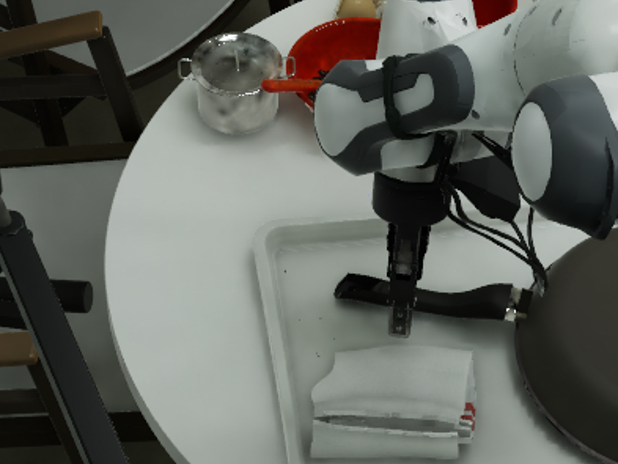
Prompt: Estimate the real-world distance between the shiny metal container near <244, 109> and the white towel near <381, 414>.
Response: around 1.5 ft

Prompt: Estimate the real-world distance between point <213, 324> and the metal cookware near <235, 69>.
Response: around 1.0 ft

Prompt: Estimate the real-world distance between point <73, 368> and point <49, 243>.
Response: around 4.1 ft

